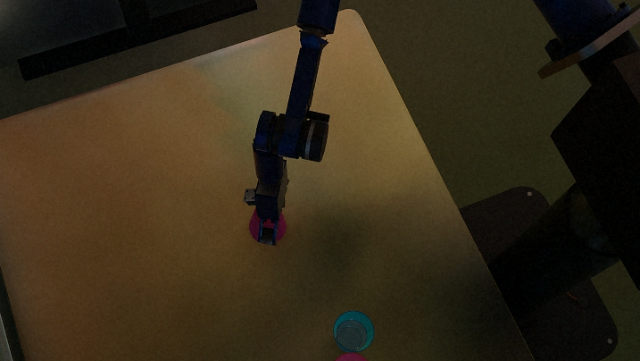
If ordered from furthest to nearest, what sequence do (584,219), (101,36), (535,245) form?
(101,36), (535,245), (584,219)

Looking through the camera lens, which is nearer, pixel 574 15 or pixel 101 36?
pixel 574 15

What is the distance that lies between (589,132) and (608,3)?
0.197 m

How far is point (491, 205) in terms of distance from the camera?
1.966 meters

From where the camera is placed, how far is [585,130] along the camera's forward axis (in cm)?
114.3

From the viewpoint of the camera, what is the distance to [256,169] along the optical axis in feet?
4.010

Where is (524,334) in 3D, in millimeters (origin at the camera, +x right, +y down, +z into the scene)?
(510, 384, 1845)

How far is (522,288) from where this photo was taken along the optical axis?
1.604 m

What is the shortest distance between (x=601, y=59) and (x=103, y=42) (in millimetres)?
1798

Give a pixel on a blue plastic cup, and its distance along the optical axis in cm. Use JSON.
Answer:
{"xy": [359, 331], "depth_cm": 143.3}

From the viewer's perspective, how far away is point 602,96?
107.4cm

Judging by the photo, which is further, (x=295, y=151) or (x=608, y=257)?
(x=608, y=257)

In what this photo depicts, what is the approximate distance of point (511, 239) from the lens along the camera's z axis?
1.935 metres

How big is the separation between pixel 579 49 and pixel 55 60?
6.086 ft

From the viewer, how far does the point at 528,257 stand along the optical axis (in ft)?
4.946

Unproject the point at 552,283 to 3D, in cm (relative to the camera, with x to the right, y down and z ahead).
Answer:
(47.2, 20.9, 150.0)

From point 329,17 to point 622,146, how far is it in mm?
468

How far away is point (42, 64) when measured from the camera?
7.966 ft
